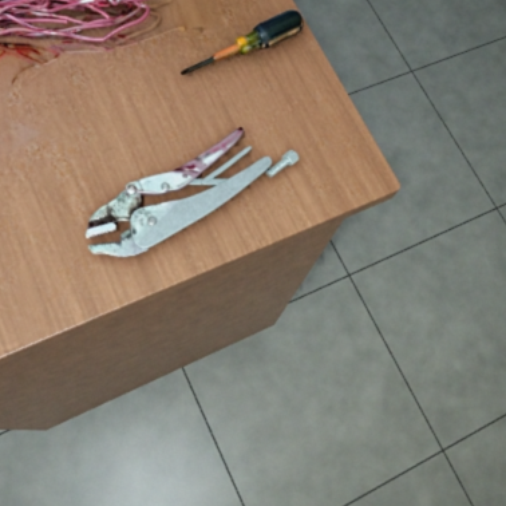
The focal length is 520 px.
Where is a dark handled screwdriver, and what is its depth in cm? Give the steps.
Location: (287, 22)
Edges: (194, 70), (302, 16)
Apparent size = √((302 - 194)² + (70 - 16)²) = 121 px
True size ≈ 12.9 cm
Depth = focal length · true size / apparent size = 520 · 12.9 / 121 = 55.4 cm
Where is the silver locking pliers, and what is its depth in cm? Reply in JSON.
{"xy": [125, 205], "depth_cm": 48.7}
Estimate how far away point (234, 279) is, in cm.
65.5
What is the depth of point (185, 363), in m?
1.151
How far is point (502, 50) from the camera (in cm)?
155.4
